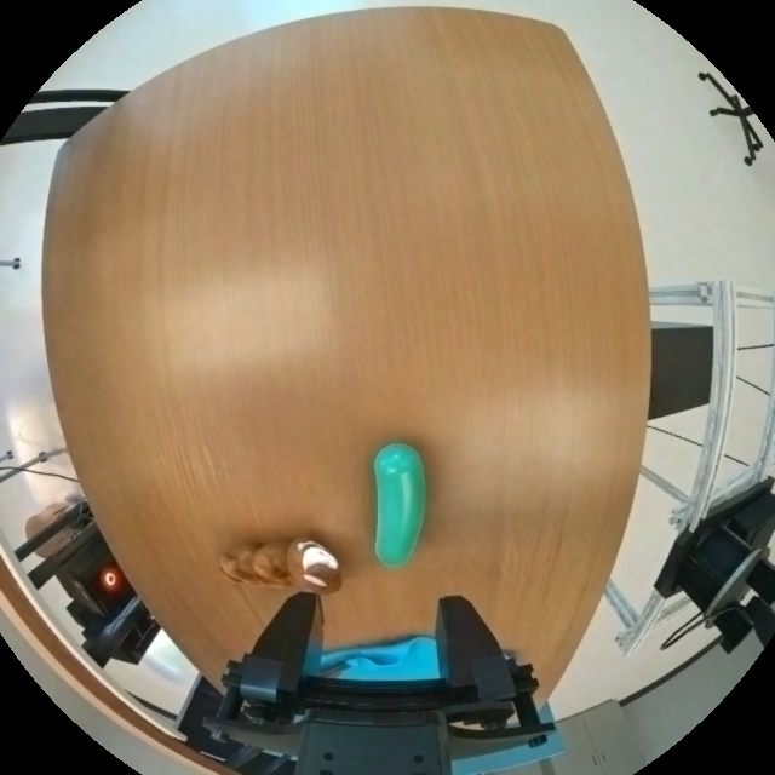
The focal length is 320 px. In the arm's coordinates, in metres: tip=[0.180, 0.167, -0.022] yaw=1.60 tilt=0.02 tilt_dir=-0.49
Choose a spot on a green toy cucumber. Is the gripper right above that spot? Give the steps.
Green toy cucumber: at (402, 505)
Spot straight below the gripper: (382, 544)
Gap right in the picture: about 0.010 m
Gap up in the picture: about 0.027 m
Picture right, in the arm's axes = (cos(yaw), sin(yaw)) = (cos(1.60), sin(1.60)) = (-0.029, 1.000)
Picture up, in the arm's axes = (-sin(yaw), cos(yaw)) = (-1.000, -0.029)
Move = gap right * picture right + gap up * picture up = 0.010 * (-0.029, 1.000) + 0.027 * (-1.000, -0.029) = (-0.027, 0.009) m
Goal = tip + move = (0.180, 0.167) + (-0.027, 0.009) = (0.153, 0.176) m
Distance to move = sqrt((-0.027)^2 + 0.009^2) = 0.028 m
Lined up (within 0.02 m)? 0.028 >= 0.02, so no
